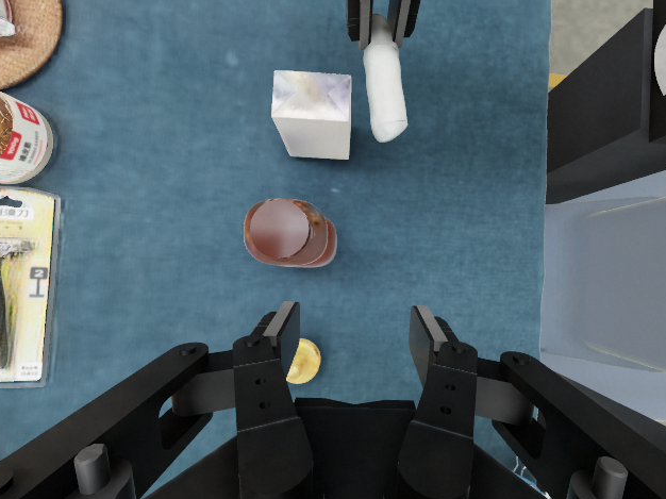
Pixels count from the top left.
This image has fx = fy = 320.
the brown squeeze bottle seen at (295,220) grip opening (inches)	1.8
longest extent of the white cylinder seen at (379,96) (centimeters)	5.9
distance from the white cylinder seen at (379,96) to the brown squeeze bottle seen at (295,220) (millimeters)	92
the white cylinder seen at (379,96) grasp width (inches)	0.9
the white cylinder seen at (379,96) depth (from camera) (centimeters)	19.8
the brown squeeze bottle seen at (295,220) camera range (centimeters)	20.2
